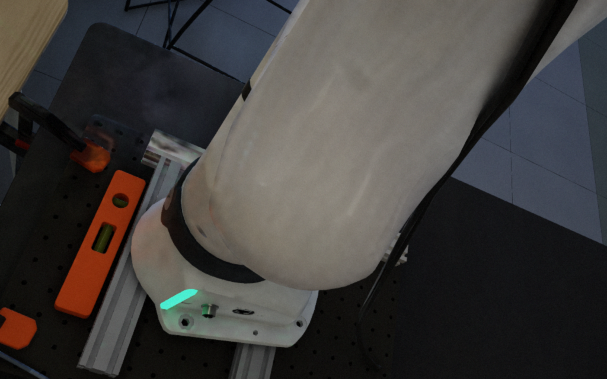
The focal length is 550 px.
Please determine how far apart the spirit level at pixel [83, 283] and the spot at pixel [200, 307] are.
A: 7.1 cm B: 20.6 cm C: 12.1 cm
C
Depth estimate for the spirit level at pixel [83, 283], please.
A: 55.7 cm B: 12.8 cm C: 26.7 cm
A
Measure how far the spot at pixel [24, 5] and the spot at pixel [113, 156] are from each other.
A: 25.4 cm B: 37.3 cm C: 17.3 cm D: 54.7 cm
A
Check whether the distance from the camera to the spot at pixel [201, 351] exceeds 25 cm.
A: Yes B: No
A
